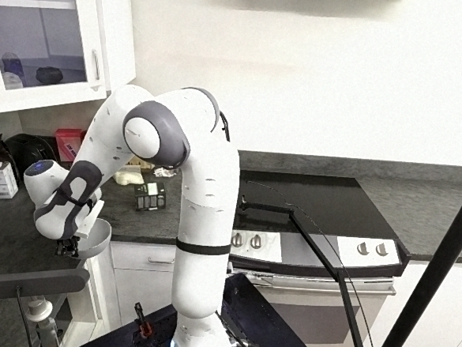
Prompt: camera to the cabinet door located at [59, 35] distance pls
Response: 100.5 cm.

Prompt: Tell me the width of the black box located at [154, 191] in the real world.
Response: 12.8 cm.

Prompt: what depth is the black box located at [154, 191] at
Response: 129.7 cm.

